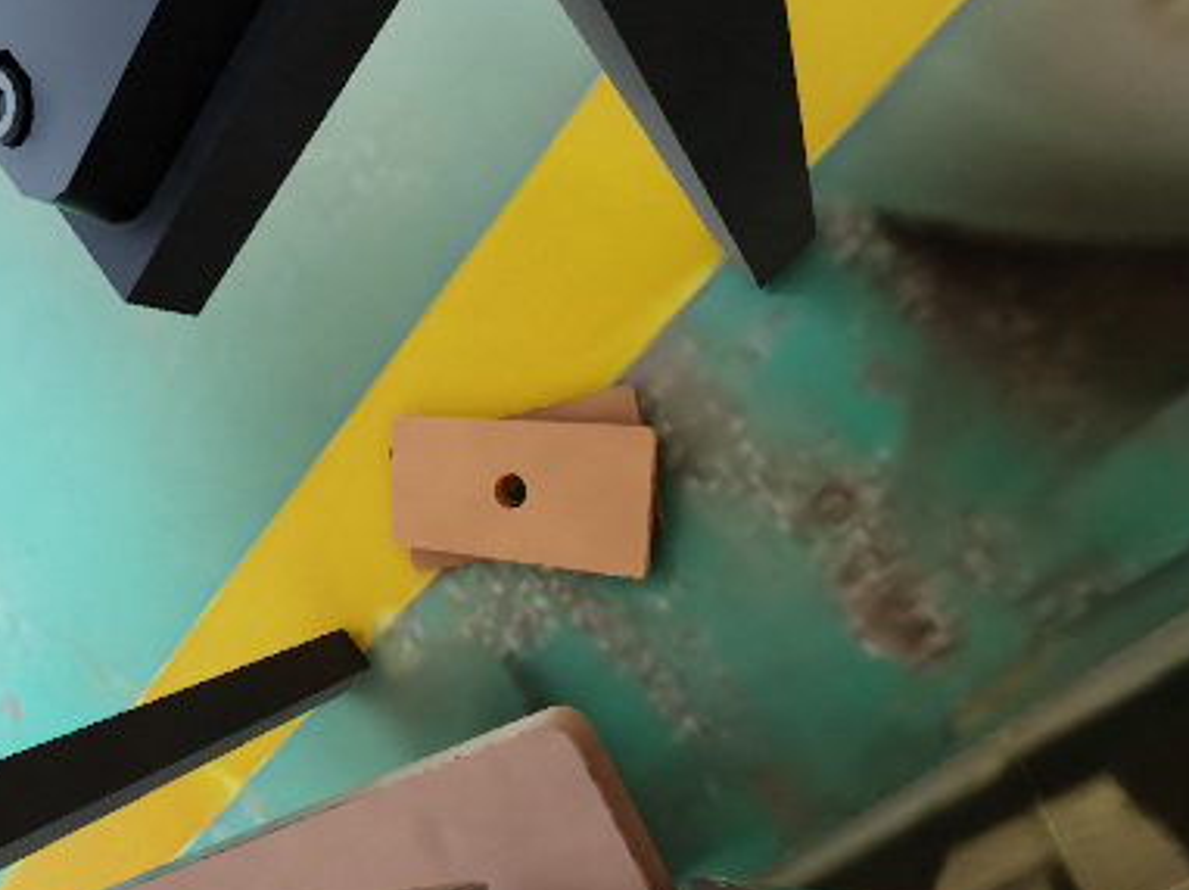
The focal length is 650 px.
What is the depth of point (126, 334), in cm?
62.3
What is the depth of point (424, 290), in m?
0.491
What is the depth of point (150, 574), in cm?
64.7
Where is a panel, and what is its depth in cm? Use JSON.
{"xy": [589, 483], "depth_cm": 43.6}
